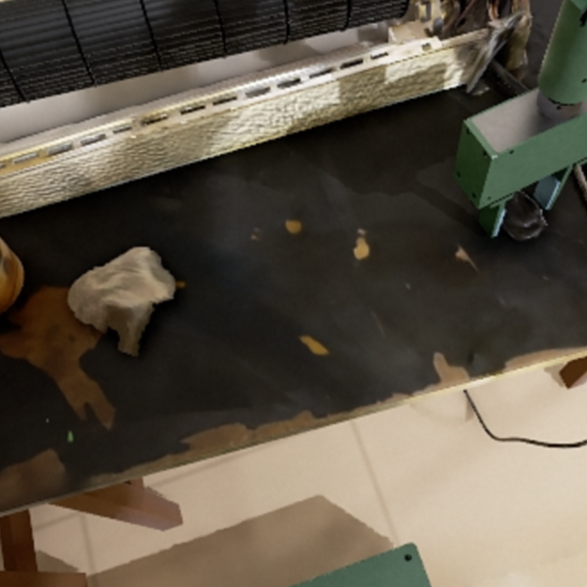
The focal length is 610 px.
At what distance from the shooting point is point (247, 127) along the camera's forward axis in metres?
0.70

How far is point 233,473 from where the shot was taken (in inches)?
51.16

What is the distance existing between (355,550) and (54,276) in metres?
0.84

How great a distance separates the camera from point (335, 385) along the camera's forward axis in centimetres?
58.7

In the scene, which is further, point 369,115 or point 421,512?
point 421,512

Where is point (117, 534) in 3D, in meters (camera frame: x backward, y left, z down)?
(-1.274, 0.363, 0.500)

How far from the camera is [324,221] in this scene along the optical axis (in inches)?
26.34

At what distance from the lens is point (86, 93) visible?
76.4 centimetres

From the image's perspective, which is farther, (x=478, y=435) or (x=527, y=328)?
(x=478, y=435)

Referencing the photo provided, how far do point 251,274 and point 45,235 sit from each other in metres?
0.23

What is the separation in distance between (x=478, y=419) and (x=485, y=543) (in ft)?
0.84

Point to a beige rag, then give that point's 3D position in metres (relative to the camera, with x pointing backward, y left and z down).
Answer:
[104,294], at (-0.630, 0.185, 0.002)

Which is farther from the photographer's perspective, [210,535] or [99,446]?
[210,535]

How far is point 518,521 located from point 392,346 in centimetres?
80.3

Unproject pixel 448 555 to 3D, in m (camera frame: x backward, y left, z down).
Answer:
(-1.174, -0.311, 0.527)

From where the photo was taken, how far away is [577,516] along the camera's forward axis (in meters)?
1.17

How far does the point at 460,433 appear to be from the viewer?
1.28 meters

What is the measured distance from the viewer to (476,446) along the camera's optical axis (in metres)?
1.26
